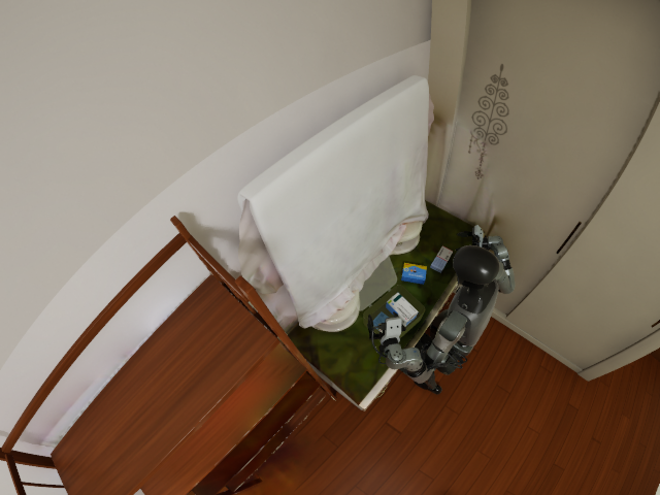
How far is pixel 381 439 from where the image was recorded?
4.968ft

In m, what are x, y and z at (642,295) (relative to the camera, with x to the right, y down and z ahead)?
(1.558, 0.239, 0.825)

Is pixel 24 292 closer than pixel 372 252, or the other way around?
pixel 24 292

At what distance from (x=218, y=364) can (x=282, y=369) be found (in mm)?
327

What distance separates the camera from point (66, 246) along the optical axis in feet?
1.194

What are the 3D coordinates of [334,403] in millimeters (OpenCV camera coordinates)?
(30, 1004, 1687)

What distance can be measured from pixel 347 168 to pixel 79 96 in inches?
25.49

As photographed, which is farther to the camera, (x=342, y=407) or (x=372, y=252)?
(x=342, y=407)

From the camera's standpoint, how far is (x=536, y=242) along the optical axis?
126.0cm

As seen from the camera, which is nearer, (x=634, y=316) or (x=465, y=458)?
(x=634, y=316)

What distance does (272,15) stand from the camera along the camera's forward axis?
0.446 meters

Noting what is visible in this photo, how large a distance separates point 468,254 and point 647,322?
4.490ft

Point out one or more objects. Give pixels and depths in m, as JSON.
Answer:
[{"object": "glossy cream-white stand", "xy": [345, 321], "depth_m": 1.229}]

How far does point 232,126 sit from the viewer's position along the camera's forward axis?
0.538 metres

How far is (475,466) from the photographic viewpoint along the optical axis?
1.302 meters

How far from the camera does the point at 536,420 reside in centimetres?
138.3

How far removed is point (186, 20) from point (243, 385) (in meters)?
0.920

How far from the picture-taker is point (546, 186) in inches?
40.68
